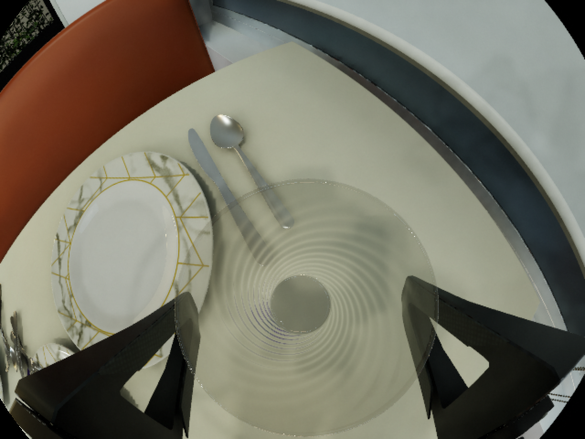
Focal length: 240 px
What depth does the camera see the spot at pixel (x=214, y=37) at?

around 56.5 cm

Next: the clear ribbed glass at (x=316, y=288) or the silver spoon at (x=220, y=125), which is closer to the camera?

the clear ribbed glass

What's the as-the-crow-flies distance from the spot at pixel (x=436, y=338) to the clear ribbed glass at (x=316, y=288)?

around 13.3 cm

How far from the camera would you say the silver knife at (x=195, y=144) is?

around 26.5 cm

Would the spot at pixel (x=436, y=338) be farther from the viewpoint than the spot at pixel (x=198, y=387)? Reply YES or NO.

NO

